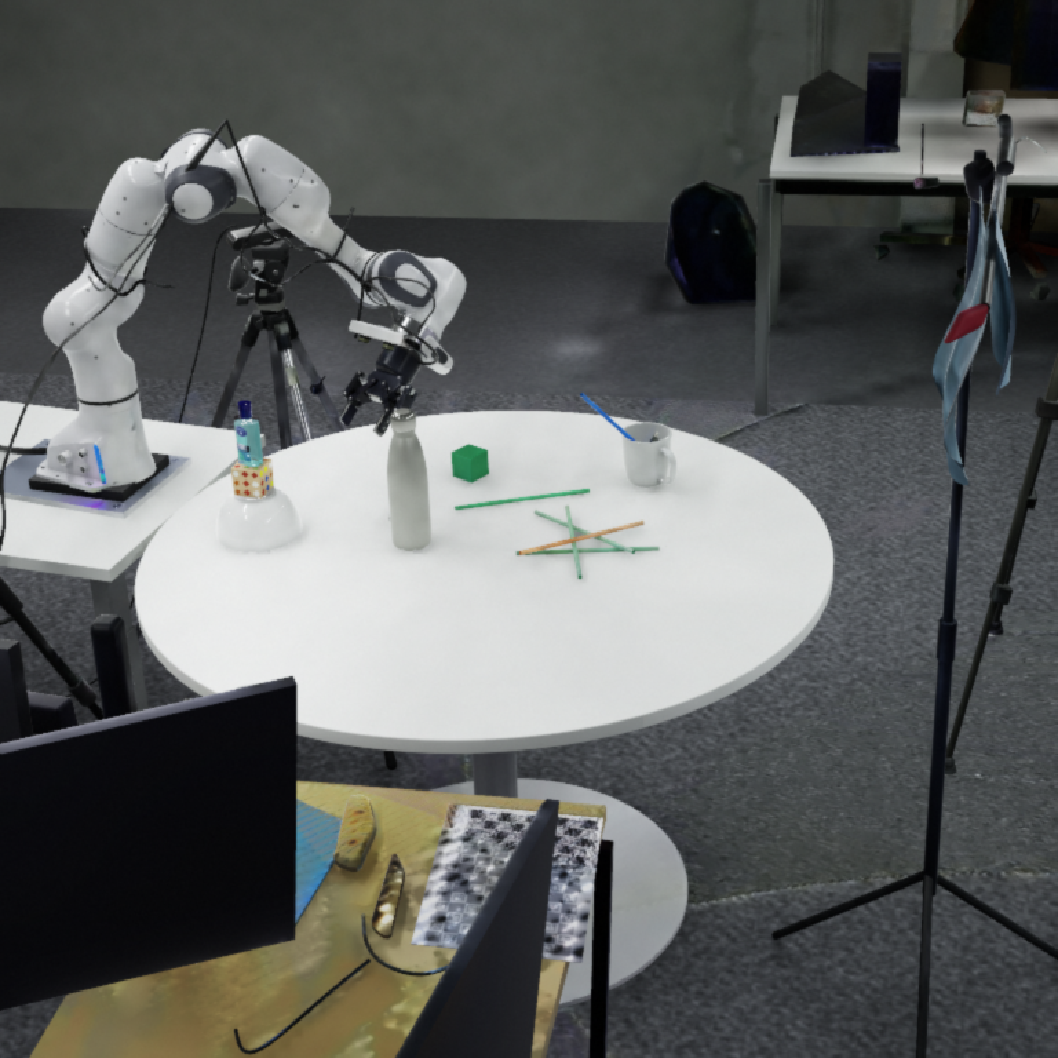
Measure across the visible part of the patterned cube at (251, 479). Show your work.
Real size ≈ 7.0 cm
Edges: (232, 482), (272, 476)
Size in the image = √((272 − 232)² + (482 − 476)²) = 40 px
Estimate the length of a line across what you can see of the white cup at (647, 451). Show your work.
Real size ≈ 12.6 cm
Edges: (644, 422), (652, 487)
Size in the image = √((652 − 644)² + (487 − 422)²) = 65 px
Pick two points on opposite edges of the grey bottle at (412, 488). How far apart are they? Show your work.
Real size ≈ 6.8 cm
Edges: (388, 490), (428, 488)
Size in the image = √((428 − 388)² + (490 − 488)²) = 40 px
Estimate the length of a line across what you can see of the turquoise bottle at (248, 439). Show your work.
Real size ≈ 8.8 cm
Edges: (246, 419), (251, 467)
Size in the image = √((251 − 246)² + (467 − 419)²) = 48 px
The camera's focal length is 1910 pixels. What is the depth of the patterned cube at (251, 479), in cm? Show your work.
Distance = focal length × real size ÷ size in the image = 1910 × 7.0 ÷ 40 = 334.2 cm
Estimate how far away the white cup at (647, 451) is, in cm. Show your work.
Distance = focal length × real size ÷ size in the image = 1910 × 12.6 ÷ 65 = 370.2 cm
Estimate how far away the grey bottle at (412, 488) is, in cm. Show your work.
Distance = focal length × real size ÷ size in the image = 1910 × 6.8 ÷ 40 = 324.7 cm
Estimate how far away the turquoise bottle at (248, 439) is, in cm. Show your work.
Distance = focal length × real size ÷ size in the image = 1910 × 8.8 ÷ 48 = 350.2 cm
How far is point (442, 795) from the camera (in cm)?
265.5
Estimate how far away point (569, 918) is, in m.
2.406
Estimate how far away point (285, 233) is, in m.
3.952
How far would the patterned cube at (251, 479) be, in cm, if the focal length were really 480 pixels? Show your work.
Distance = focal length × real size ÷ size in the image = 480 × 7.0 ÷ 40 = 84.0 cm
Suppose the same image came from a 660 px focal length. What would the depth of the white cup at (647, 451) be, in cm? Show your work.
Distance = focal length × real size ÷ size in the image = 660 × 12.6 ÷ 65 = 127.9 cm
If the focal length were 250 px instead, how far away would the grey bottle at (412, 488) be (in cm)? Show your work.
Distance = focal length × real size ÷ size in the image = 250 × 6.8 ÷ 40 = 42.5 cm
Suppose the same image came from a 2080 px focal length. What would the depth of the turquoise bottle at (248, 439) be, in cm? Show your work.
Distance = focal length × real size ÷ size in the image = 2080 × 8.8 ÷ 48 = 381.3 cm
